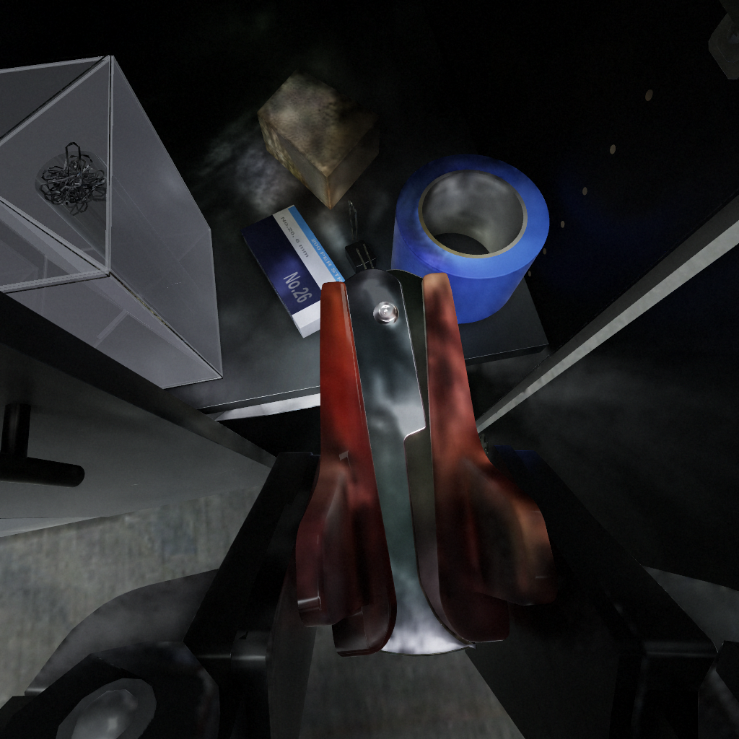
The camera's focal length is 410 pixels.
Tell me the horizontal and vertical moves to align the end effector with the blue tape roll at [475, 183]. Right: 78 mm, up: 107 mm.
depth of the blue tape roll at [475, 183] 322 mm.
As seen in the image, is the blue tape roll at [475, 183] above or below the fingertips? Above.
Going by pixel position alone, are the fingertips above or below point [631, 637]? Above.
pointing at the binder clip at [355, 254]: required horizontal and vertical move Left: 18 mm, up: 54 mm.
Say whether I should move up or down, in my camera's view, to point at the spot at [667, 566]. Down.
